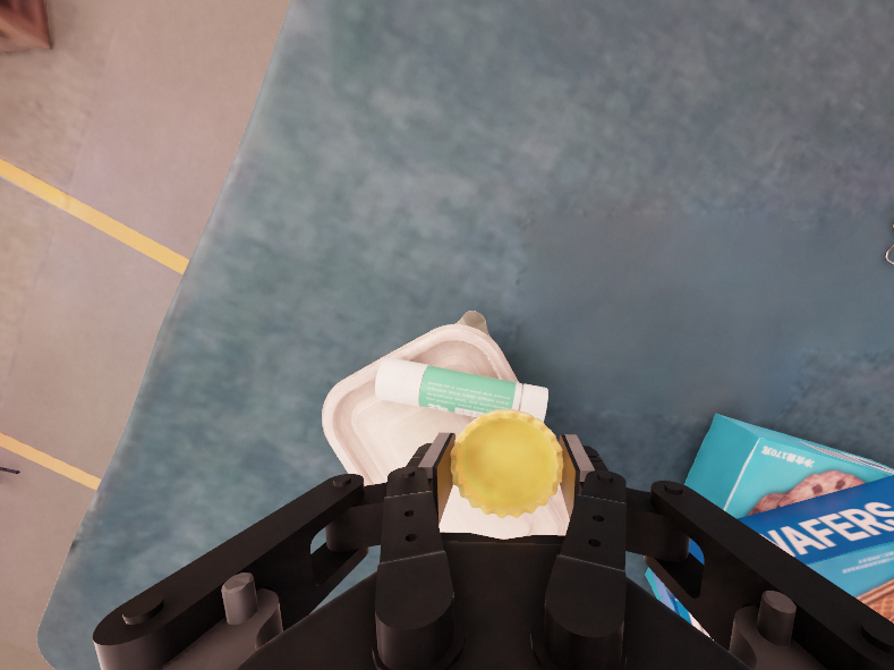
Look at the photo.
Does a 2 centimetres opening suffice to grasp the yellow fluted cup at (x=502, y=461) across its width? (yes/no)
No
What's the as-the-crow-flies distance from the yellow fluted cup at (x=502, y=461) to the light blue cookie box at (x=755, y=460)? Round it. Use a full sentence.
The Euclidean distance from the yellow fluted cup at (x=502, y=461) to the light blue cookie box at (x=755, y=460) measures 19 centimetres.
The yellow fluted cup at (x=502, y=461) or the light blue cookie box at (x=755, y=460), which one's closer? Use a full sentence.
For the light blue cookie box at (x=755, y=460) versus the yellow fluted cup at (x=502, y=461), closer to the camera is the yellow fluted cup.
